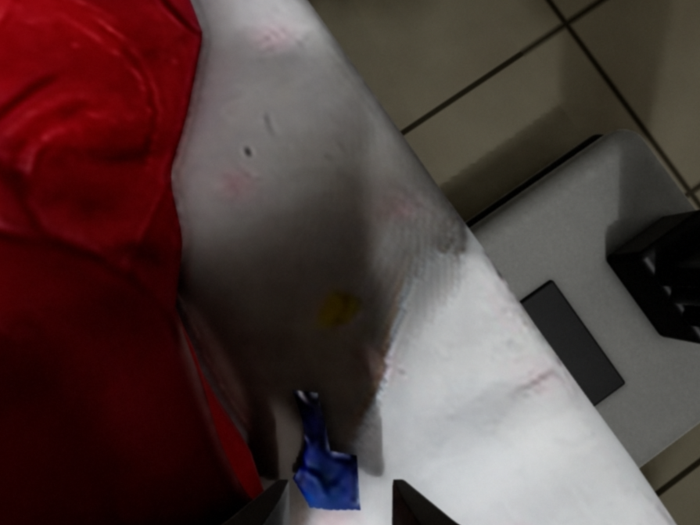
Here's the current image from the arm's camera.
**Question:** distance from camera to the small blue fabric scrap at pixel column 314, row 476? Reply in plain English.
**Answer:** Seen from the camera, the small blue fabric scrap at pixel column 314, row 476 lies at a depth of 0.12m.

**Question:** Is the surface at column 231, row 483 nearer the camera than the surface at column 479, row 33, or is it the reverse? Reply in plain English.
**Answer:** Depth-wise, of the surface at column 231, row 483 and the surface at column 479, row 33, the nearer is the surface at column 231, row 483.

**Question:** Tell me if the surface at column 650, row 434 is beyond 0.3m from the camera. Reply YES or NO.
**Answer:** YES

**Question:** Out of the surface at column 138, row 451 and the surface at column 671, row 3, which one is the farther away? Reply in plain English.
**Answer:** Between the surface at column 138, row 451 and the surface at column 671, row 3, the object deeper in the scene is the surface at column 671, row 3.

**Question:** Tell me how far it is between the small blue fabric scrap at pixel column 314, row 476 and the surface at column 138, row 451. Reply in plain English.
**Answer:** Straight-line distance, the small blue fabric scrap at pixel column 314, row 476 to the surface at column 138, row 451: 0.05m.

**Question:** Determine whether the surface at column 1, row 156 is positioned at a distance of less than 0.066m from the camera. Reply YES or NO.
**Answer:** NO

